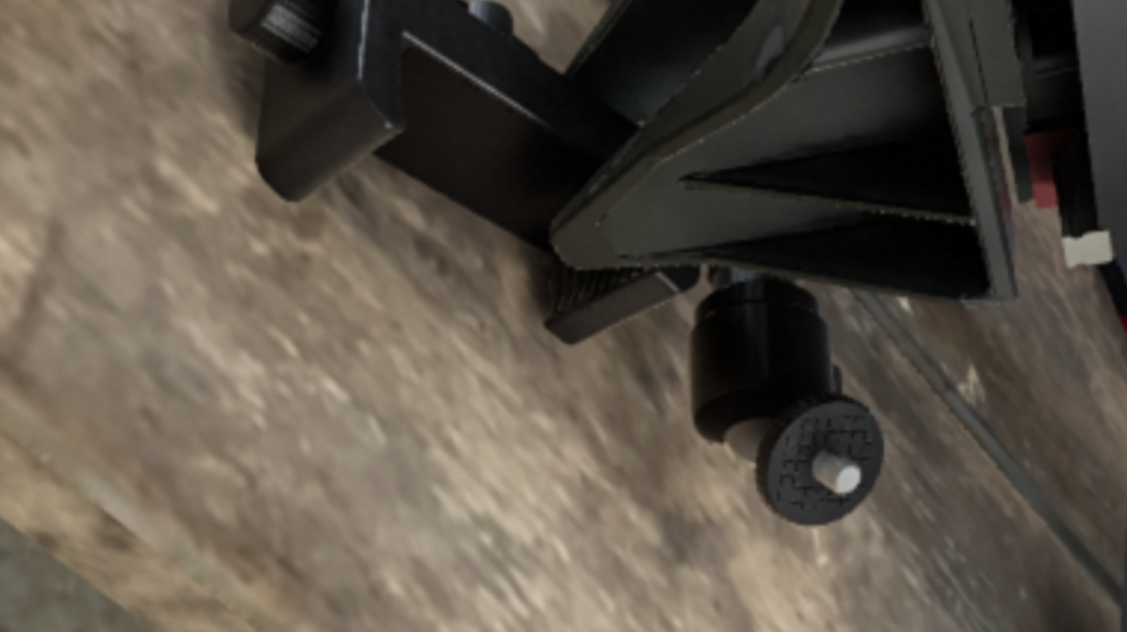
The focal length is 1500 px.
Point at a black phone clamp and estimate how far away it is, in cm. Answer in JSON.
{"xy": [372, 66], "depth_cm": 23.7}
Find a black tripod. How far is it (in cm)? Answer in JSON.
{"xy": [790, 372], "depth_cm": 28.6}
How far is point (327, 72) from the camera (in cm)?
24.3
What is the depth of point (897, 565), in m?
0.369
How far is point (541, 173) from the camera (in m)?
0.278
